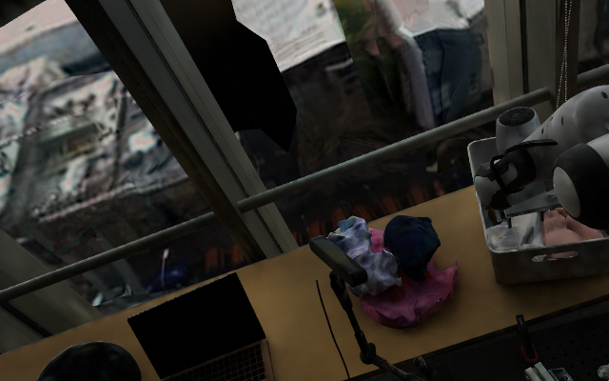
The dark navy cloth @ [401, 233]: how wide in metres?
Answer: 0.15 m
